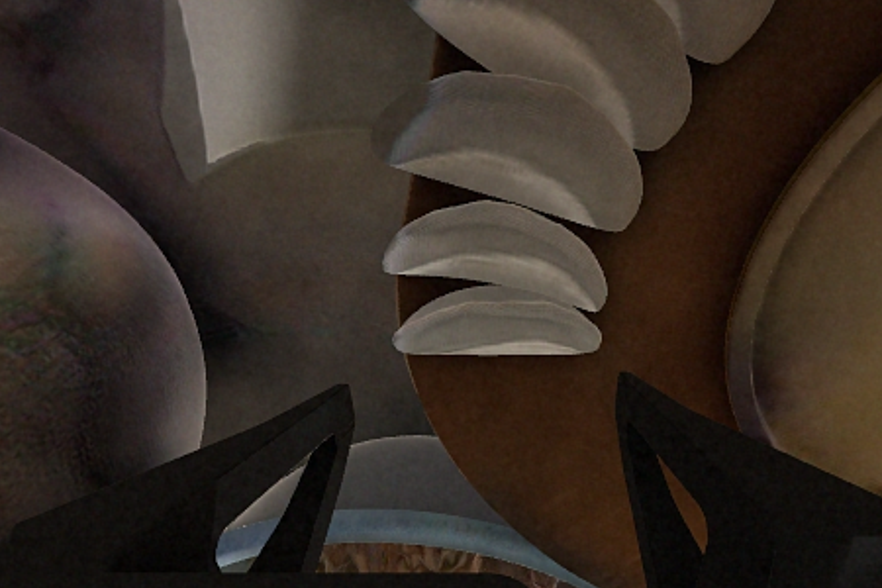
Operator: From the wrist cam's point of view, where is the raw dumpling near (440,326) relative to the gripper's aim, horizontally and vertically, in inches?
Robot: 0.5 inches left and 0.6 inches up
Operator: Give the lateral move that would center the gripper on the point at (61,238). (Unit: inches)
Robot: 6.2 inches left
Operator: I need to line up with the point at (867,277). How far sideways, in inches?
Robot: 4.5 inches right
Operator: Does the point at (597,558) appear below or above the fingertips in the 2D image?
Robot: below
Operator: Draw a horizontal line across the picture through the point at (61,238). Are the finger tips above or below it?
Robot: below
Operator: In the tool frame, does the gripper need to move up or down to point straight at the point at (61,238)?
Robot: up
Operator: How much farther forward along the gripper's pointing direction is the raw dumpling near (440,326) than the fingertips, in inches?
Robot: 0.6 inches
